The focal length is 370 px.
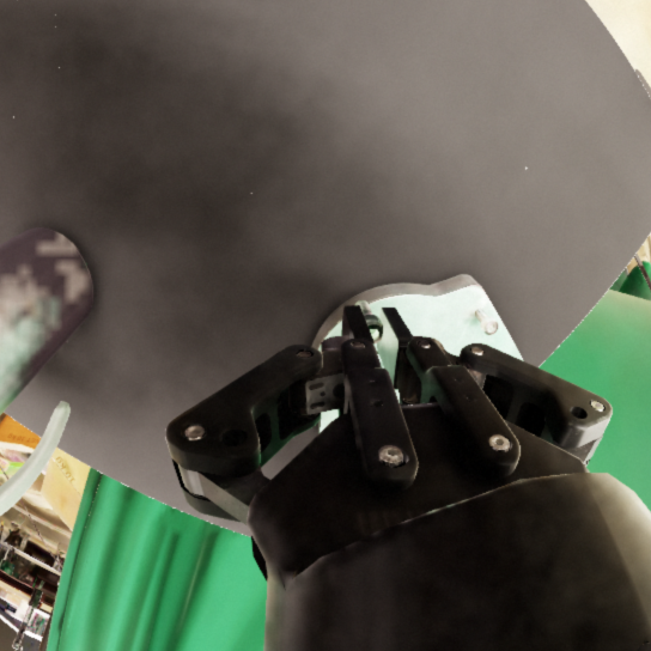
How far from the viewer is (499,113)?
0.212 metres

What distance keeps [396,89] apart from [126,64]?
18.2 centimetres

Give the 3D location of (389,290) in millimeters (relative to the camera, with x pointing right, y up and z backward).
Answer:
(47, 25, -266)

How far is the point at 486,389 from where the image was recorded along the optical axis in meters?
0.131

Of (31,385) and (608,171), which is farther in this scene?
(31,385)

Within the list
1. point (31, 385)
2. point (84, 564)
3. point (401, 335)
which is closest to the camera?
point (401, 335)

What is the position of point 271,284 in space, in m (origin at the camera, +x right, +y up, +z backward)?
(-0.040, 0.030, -0.270)

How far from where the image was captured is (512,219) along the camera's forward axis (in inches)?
10.00

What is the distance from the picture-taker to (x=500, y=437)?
76mm

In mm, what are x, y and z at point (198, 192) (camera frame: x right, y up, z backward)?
(-86, 90, -231)

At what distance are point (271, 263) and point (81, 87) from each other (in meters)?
0.194

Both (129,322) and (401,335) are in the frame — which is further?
(129,322)

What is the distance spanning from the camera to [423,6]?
173mm

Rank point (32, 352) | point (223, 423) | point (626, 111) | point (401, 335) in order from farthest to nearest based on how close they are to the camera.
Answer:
1. point (626, 111)
2. point (32, 352)
3. point (401, 335)
4. point (223, 423)

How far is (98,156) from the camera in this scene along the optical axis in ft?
0.684

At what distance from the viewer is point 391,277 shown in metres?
0.273

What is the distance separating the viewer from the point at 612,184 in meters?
0.240

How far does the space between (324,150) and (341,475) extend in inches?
8.17

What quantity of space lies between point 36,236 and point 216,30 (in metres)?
0.193

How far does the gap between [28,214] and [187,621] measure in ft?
1.793

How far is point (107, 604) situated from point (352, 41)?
2.359 ft

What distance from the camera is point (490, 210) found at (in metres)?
0.250

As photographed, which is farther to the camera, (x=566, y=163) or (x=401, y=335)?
(x=566, y=163)
